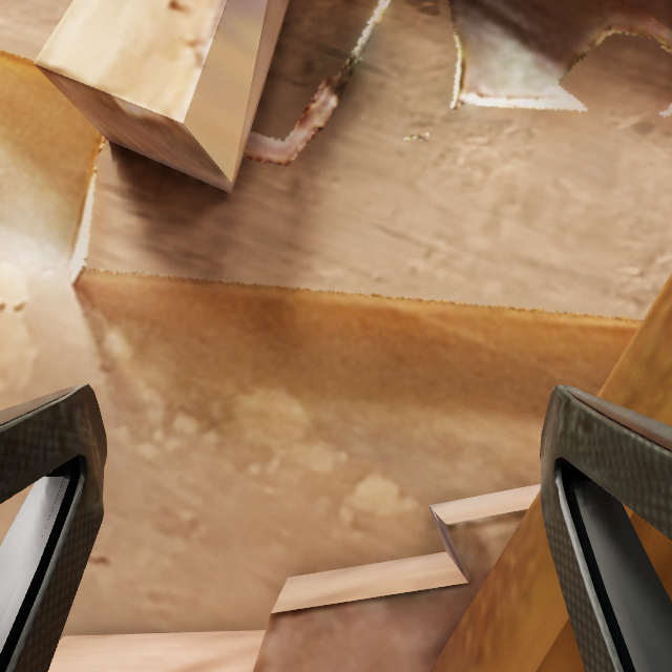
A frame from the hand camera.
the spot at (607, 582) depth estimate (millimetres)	72
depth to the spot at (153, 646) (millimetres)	177
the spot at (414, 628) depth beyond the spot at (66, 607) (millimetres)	73
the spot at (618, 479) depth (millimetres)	65
